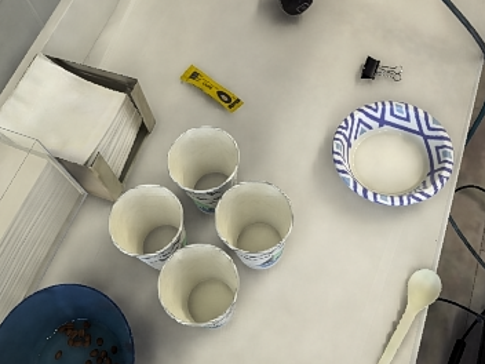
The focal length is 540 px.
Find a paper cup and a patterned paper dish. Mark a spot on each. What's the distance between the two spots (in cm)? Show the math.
Paper cup: at (208, 277), depth ≈ 67.3 cm
Patterned paper dish: at (374, 134), depth ≈ 74.7 cm
Difference in the image plane ≈ 29.4 cm
Depth difference = 74.7 − 67.3 = 7.4 cm
Distance = √(difference in the image plane² + depth difference²) = √(29.4² + 7.4²) = 30.3 cm
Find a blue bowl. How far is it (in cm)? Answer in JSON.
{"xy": [31, 332], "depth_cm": 66.0}
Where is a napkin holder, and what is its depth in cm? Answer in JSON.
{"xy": [101, 171], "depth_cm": 68.7}
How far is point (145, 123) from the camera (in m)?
0.772
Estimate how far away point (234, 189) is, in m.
0.621
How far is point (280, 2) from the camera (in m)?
0.845
